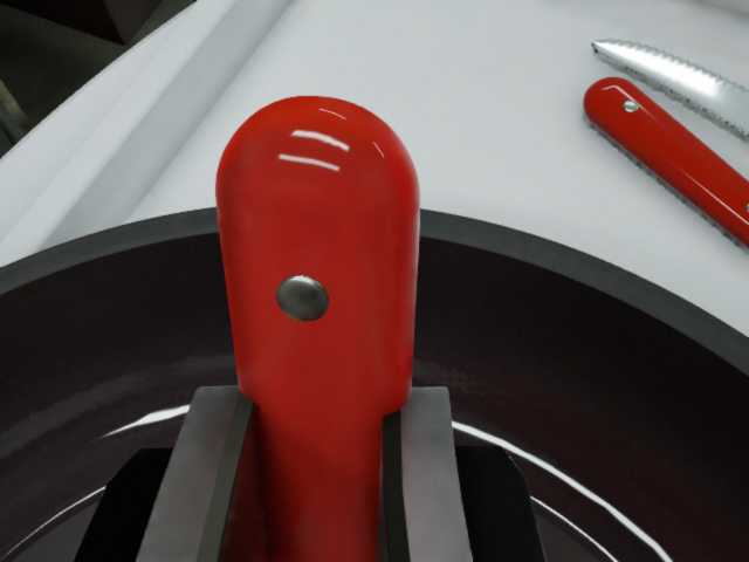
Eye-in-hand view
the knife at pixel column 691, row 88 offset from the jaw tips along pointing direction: 20.7 cm
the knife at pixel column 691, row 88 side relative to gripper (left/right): Right
